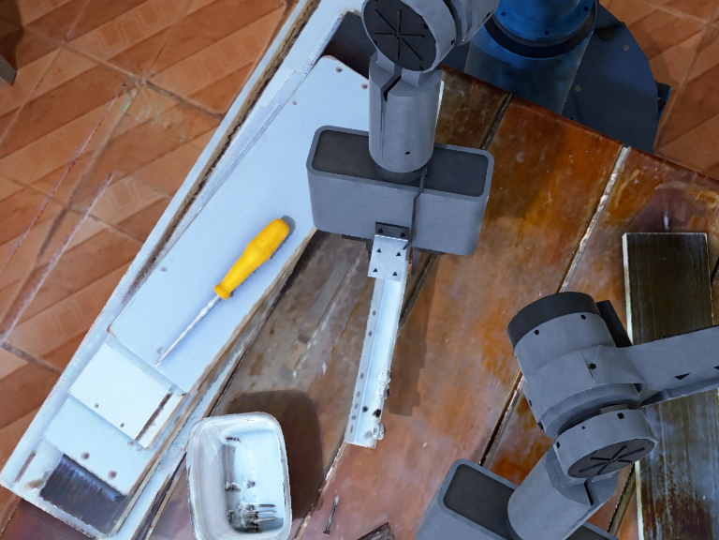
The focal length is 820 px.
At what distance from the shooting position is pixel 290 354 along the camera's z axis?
0.840 m

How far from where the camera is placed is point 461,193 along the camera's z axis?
1.965ft

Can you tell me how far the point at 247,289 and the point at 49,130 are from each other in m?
1.212

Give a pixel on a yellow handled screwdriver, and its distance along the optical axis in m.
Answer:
[259, 250], 0.761 m

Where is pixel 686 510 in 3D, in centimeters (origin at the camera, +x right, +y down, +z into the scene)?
(30.8, 22.6, 77.1)

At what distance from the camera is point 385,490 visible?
804mm

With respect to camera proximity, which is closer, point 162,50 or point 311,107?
point 311,107

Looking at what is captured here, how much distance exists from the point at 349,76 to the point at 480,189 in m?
0.279

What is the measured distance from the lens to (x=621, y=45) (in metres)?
1.483

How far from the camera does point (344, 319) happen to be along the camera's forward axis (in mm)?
846

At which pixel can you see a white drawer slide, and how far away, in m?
[374,397], 0.725 m

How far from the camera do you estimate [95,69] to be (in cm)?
182.4

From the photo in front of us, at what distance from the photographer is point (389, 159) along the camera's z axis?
0.572 m

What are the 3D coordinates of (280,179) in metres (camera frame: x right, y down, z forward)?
(-0.077, -0.088, 0.801)

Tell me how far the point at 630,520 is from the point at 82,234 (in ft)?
4.292

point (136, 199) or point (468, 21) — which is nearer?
point (468, 21)

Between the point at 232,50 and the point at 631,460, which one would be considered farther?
the point at 232,50

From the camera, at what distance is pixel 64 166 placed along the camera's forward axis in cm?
177.4

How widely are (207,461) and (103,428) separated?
10.6cm
